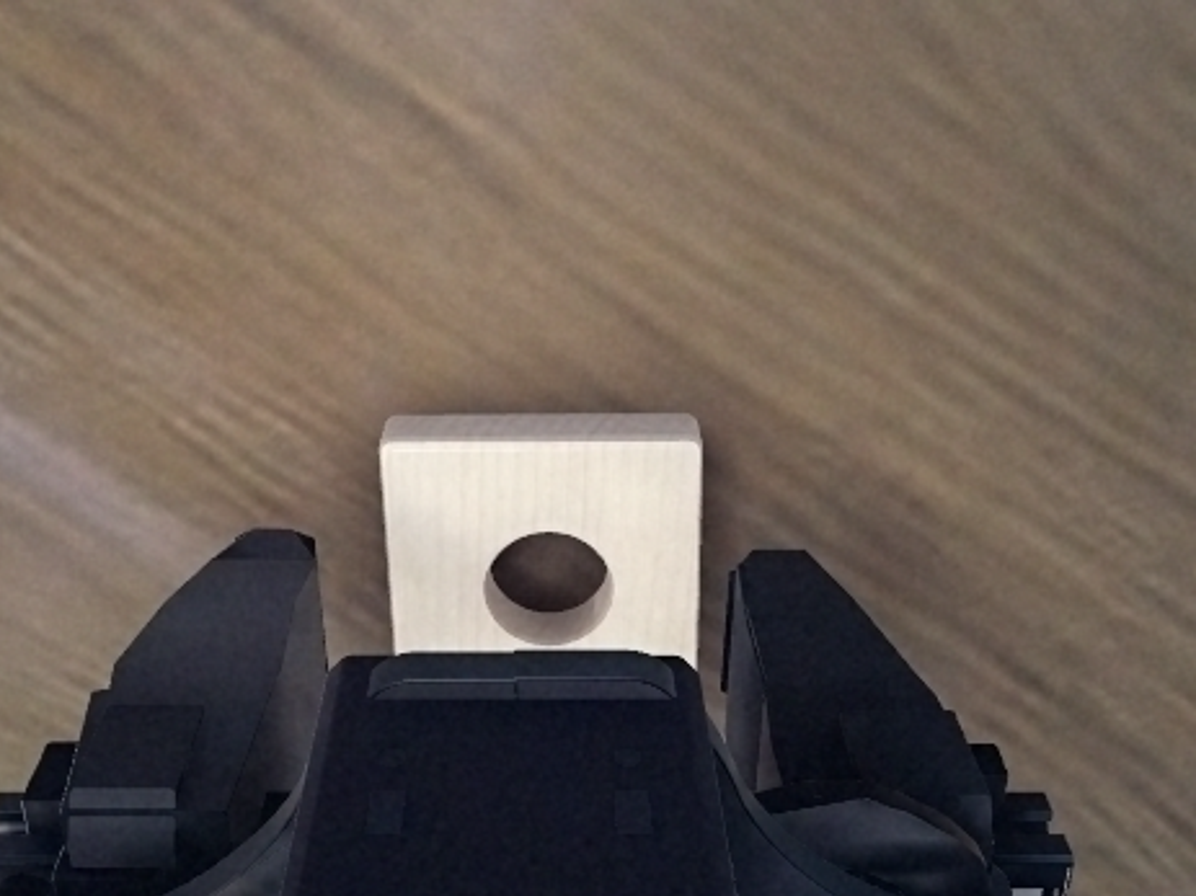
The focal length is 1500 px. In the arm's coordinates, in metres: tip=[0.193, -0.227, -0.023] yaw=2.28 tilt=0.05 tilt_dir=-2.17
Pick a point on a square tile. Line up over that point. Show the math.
Square tile: at (657, 458)
Where the gripper would land: (528, 531)
Error right in the picture ~ 0.017 m
Error up in the picture ~ 0.011 m
Picture right, in the arm's axes = (cos(yaw), sin(yaw)) = (cos(2.28), sin(2.28)) = (-0.651, 0.759)
Picture up, in the arm's axes = (-sin(yaw), cos(yaw)) = (-0.759, -0.651)
Move = error right * picture right + error up * picture up = 0.017 * (-0.651, 0.759) + 0.011 * (-0.759, -0.651) = (-0.019, 0.006) m
Goal = tip + move = (0.193, -0.227) + (-0.019, 0.006) = (0.174, -0.221) m
Distance to move = sqrt((-0.019)**2 + 0.006**2) = 0.01992 m
Lined up before the move (within 0.02 m)? 0.01992 < 0.02, so yes
